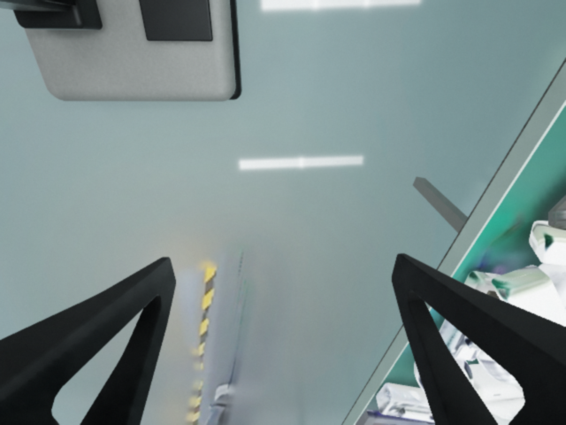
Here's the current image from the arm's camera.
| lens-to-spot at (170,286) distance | 4 inches |
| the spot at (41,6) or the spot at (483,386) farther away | the spot at (41,6) |
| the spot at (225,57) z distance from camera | 27 inches |
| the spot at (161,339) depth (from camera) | 4 inches |
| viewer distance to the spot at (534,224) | 11 inches |
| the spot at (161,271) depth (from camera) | 4 inches |
